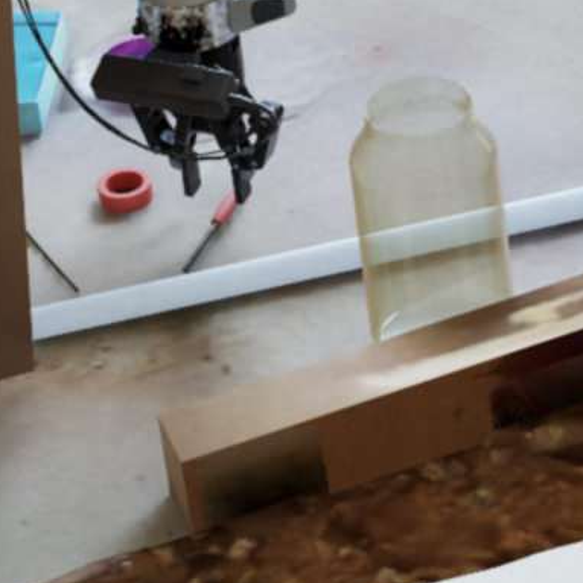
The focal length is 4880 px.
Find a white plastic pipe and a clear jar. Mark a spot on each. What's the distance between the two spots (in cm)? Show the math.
White plastic pipe: at (181, 289), depth ≈ 418.9 cm
Clear jar: at (396, 172), depth ≈ 397.5 cm
Gap across the image ≈ 20.3 cm
Depth gap = 418.9 - 397.5 = 21.4 cm
Total distance = sqrt(gap across the image^2 + depth gap^2) = sqrt(20.3^2 + 21.4^2) = 29.5 cm
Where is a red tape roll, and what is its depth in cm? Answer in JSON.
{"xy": [139, 195], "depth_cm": 432.9}
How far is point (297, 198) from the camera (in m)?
4.323
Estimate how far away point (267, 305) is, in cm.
419.5
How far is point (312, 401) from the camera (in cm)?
393.9
